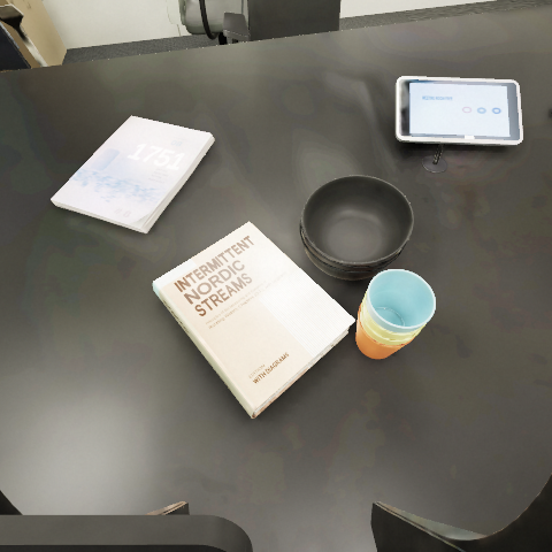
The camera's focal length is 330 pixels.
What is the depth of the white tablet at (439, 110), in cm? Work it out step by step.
Actual size ≈ 26.9 cm
Edges: (395, 109), (520, 113)
Size in pixels = √((520 - 395)² + (113 - 109)²) = 125 px
Depth = focal length · actual size / size in pixels = 330 · 26.9 / 125 = 71.0 cm
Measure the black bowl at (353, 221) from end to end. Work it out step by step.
Actual size ≈ 17.3 cm
Edges: (301, 220), (414, 220)
Size in pixels = 414 - 301 = 113 px
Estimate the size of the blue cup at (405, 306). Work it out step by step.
Actual size ≈ 7.8 cm
Edges: (375, 276), (423, 324)
Size in pixels = √((423 - 375)² + (324 - 276)²) = 68 px
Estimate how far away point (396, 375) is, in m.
0.479
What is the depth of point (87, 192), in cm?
64.4
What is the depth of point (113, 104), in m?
0.833
